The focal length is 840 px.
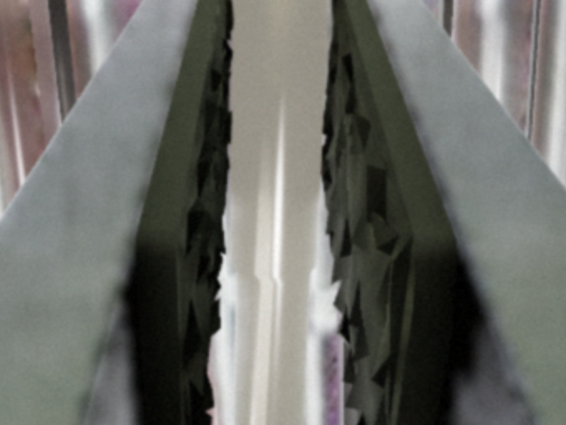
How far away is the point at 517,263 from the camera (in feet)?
0.123

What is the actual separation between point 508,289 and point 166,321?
1.6cm

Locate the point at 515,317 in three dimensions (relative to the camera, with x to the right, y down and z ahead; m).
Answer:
(0.009, 0.004, 0.034)

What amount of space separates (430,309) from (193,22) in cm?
3.8

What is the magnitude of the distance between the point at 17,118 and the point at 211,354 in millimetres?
48

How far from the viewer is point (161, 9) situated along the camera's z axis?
7.1 centimetres

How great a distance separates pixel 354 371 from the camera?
61mm

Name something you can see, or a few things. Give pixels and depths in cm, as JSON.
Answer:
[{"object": "rod", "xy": [264, 248], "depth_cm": 8.8}]

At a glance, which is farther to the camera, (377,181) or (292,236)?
(292,236)

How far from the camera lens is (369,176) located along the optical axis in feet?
0.165

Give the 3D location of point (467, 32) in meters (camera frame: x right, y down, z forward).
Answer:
(0.027, -0.027, 0.127)

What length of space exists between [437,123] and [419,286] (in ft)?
0.045

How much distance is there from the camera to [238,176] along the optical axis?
0.087 meters

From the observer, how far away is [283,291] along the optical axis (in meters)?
0.090

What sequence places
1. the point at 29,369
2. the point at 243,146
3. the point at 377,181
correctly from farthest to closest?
1. the point at 243,146
2. the point at 377,181
3. the point at 29,369

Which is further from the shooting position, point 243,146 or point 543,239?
point 243,146

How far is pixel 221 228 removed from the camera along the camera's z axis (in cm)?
7.6

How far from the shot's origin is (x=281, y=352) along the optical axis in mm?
92
